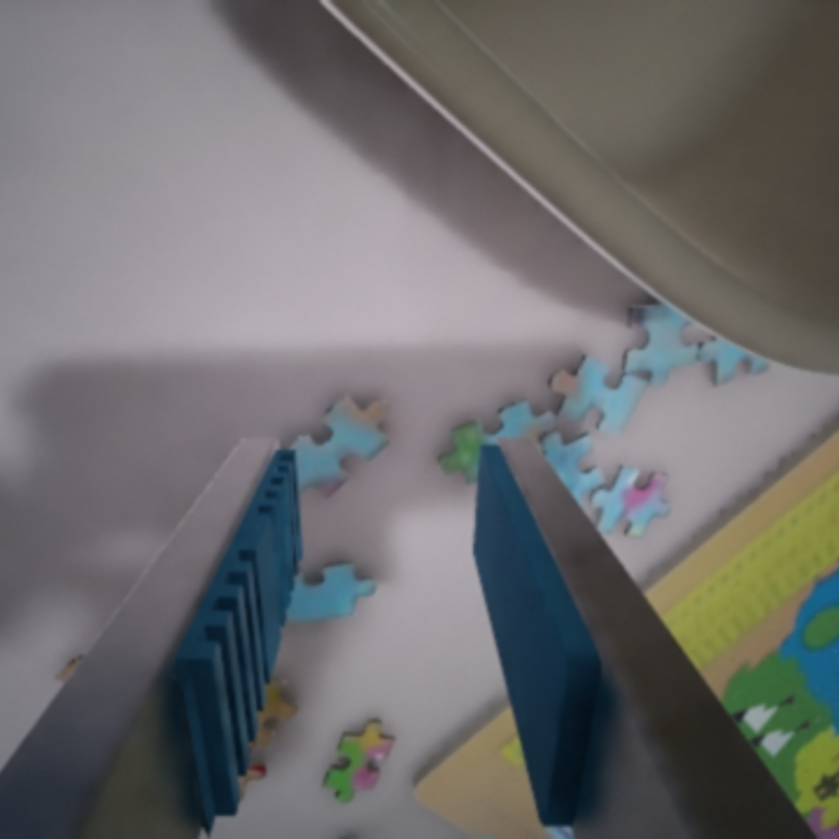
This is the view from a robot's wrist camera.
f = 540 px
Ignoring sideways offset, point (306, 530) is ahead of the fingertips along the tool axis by 69 millimetres.
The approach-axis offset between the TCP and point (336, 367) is 73 millimetres.
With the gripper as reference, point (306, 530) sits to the left.
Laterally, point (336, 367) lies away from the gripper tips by 15 millimetres left.
